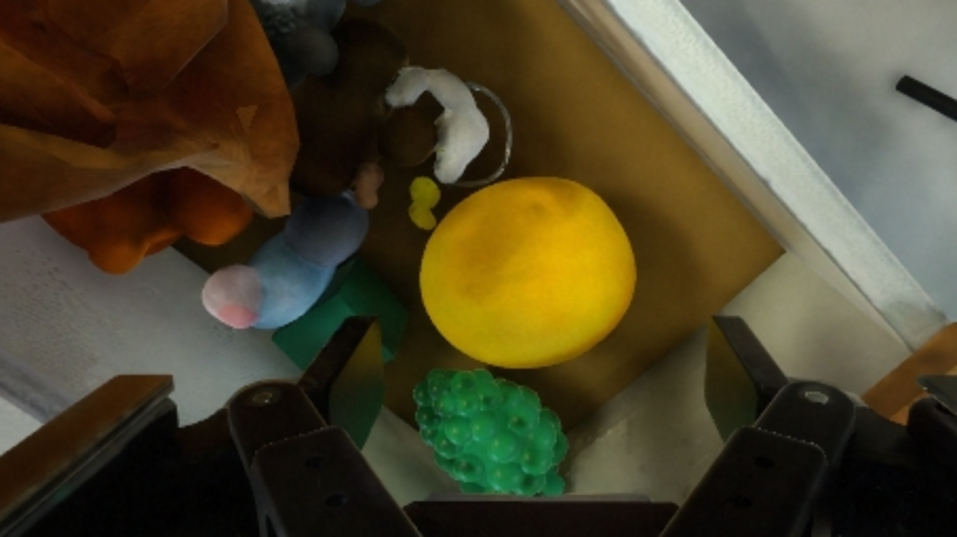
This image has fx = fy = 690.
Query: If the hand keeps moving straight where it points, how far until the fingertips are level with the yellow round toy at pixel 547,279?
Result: approximately 2.4 cm
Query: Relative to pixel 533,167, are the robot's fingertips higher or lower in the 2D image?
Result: lower
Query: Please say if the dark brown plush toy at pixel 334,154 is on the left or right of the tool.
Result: left
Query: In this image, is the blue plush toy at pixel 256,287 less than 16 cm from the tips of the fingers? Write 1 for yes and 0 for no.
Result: 1
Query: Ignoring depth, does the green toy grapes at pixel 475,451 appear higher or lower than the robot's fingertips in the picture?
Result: lower
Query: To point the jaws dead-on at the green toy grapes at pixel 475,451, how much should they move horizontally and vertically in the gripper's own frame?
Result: left: 2.3 cm, then down: 6.4 cm
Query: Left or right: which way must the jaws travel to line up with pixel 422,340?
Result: left
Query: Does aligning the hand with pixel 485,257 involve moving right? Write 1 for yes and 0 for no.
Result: 0
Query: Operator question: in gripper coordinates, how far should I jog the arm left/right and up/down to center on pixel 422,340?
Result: left: 4.5 cm, then down: 3.9 cm
